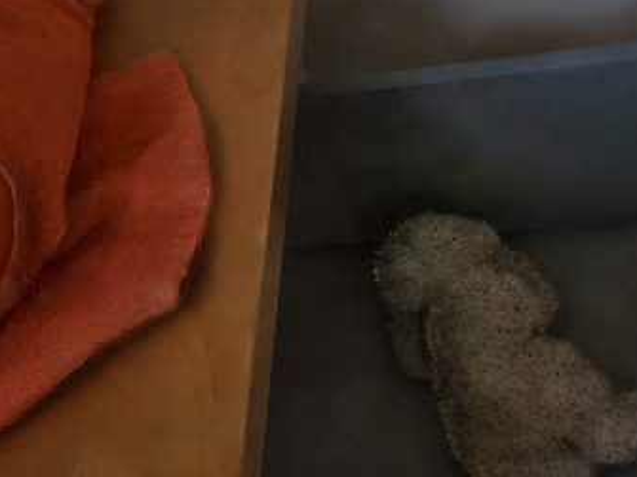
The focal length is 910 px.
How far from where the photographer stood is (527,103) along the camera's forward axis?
513 mm

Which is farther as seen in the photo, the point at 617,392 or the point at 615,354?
the point at 615,354

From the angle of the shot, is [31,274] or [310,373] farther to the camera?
[310,373]

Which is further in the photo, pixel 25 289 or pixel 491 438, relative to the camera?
pixel 491 438

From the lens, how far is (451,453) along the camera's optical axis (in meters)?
0.551

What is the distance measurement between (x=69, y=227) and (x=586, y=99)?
0.289 meters

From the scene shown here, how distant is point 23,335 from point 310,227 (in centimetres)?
28.9

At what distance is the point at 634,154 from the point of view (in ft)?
1.792

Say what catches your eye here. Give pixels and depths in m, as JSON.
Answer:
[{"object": "stuffed plush animal", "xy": [518, 413], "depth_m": 0.503}]

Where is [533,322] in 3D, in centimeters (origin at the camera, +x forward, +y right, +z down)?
(53.1, 12.4, 4.8)

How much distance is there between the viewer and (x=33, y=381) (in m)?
0.362

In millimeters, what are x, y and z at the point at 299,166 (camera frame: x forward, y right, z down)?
(576, -12, -46)

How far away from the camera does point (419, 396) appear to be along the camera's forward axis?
57.5 cm

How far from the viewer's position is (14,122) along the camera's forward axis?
0.393 metres

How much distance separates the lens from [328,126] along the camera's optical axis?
0.541 meters

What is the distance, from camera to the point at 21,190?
38.4cm

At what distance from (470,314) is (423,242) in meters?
0.059

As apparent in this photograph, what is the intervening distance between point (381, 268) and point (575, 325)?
127mm
